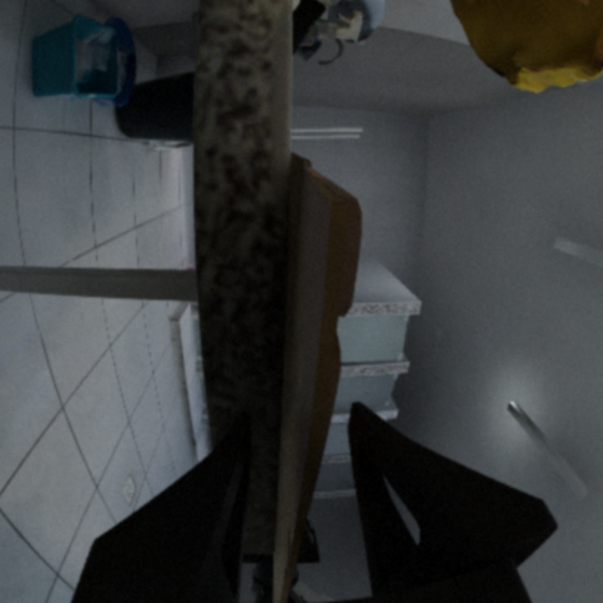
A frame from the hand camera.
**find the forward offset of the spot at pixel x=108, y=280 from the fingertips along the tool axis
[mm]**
260 mm

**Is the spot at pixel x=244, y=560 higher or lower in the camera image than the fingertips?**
Lower

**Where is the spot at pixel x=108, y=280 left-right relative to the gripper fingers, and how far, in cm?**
Left: 20 cm

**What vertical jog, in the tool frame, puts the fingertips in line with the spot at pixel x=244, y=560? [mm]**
Down: 343 mm

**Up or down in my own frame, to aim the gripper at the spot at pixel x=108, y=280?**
Down

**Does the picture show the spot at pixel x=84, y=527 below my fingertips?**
Yes

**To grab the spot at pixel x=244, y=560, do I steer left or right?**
Left

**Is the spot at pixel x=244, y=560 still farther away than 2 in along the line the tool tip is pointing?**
Yes

